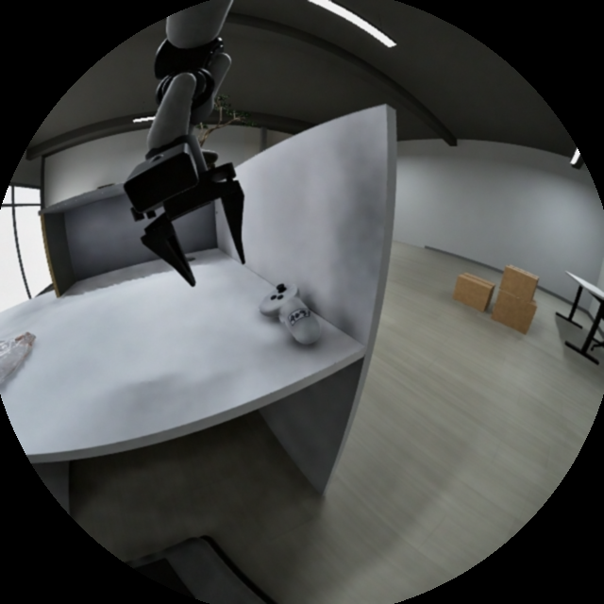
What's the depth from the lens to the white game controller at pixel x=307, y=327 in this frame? The white game controller at pixel x=307, y=327 sits about 9.8 in away.
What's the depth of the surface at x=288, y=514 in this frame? The surface at x=288, y=514 sits about 20.2 in away.
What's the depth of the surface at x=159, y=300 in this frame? The surface at x=159, y=300 sits about 15.0 in away.
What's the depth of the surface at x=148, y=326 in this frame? The surface at x=148, y=326 sits about 11.5 in away.
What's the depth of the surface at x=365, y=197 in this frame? The surface at x=365, y=197 sits about 8.2 in away.
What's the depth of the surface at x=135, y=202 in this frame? The surface at x=135, y=202 sits about 3.4 in away.
